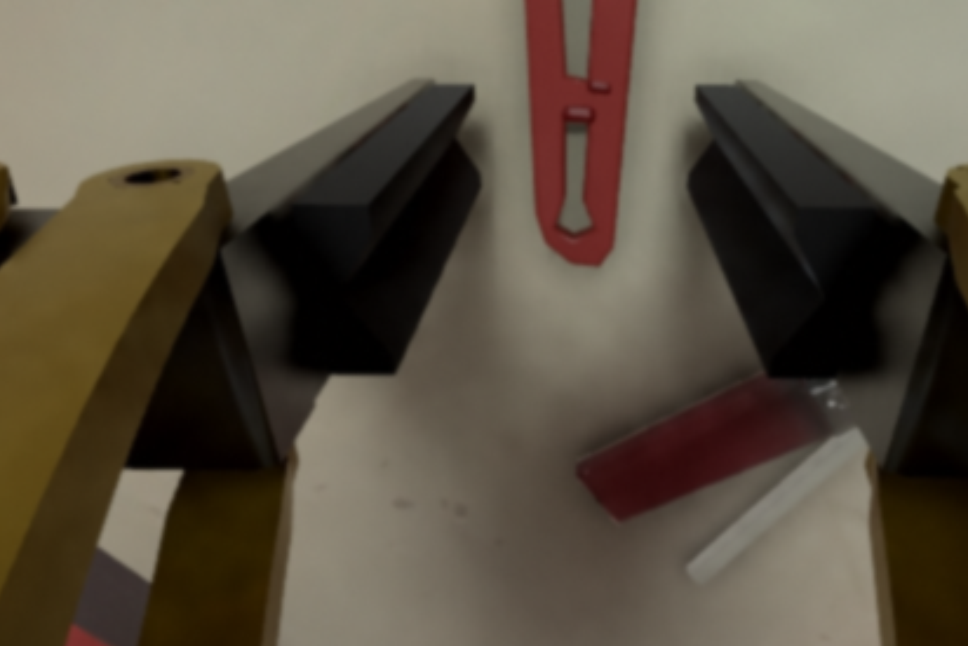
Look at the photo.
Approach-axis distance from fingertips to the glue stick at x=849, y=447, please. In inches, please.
0.3 in.
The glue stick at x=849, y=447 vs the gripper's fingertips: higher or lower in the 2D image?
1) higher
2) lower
2
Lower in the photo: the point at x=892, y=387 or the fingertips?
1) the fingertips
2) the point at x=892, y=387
2
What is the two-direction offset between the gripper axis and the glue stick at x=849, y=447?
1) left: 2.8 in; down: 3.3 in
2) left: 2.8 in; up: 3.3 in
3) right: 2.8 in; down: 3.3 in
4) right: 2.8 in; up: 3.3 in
3
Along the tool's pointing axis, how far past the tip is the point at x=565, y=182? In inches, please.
0.4 in.
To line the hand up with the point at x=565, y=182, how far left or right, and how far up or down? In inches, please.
Left: 0.2 in; down: 0.5 in.
